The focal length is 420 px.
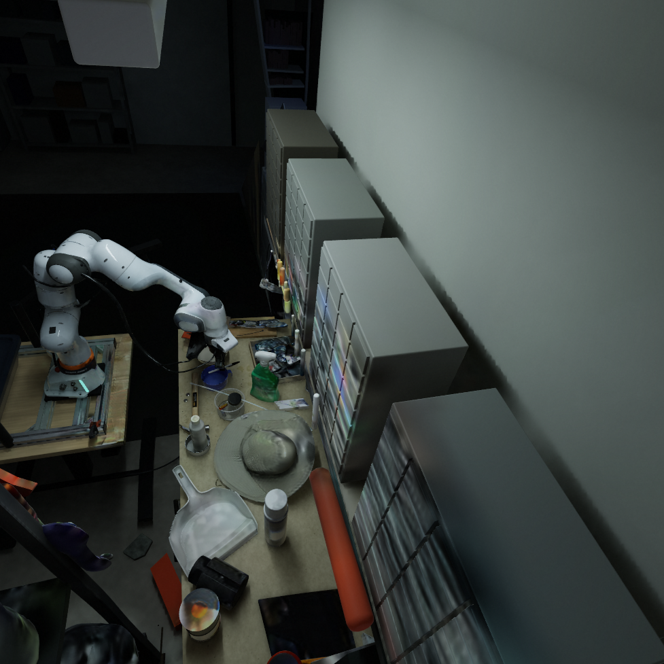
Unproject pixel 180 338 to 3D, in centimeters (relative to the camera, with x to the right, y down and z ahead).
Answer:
(-69.0, 3.1, 189.6)

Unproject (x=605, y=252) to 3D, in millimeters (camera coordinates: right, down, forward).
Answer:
(331, -96, 509)

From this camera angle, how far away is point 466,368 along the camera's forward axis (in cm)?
82.4

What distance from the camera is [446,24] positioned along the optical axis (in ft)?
2.512

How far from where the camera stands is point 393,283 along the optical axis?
2.488 feet

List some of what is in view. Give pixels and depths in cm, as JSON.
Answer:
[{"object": "black cylinder", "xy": [208, 578], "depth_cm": 114.2}, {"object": "green spray bottle", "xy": [263, 386], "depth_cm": 163.6}, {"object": "sun hat", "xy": [247, 450], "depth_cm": 141.7}, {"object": "dustpan", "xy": [227, 529], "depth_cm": 132.2}]

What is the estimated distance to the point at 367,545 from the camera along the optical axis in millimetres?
727

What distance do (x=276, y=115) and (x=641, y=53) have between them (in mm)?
1106

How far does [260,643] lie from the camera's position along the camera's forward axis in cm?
112.4

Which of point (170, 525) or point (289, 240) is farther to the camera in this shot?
point (170, 525)

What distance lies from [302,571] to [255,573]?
0.142 metres

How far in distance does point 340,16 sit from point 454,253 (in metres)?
0.943

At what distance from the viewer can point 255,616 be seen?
1.166 metres

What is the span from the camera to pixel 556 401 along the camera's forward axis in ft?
1.998

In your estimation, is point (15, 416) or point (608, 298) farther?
point (15, 416)

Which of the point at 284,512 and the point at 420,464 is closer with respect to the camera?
the point at 420,464

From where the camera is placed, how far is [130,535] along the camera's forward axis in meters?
2.123

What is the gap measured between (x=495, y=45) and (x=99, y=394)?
5.773 ft
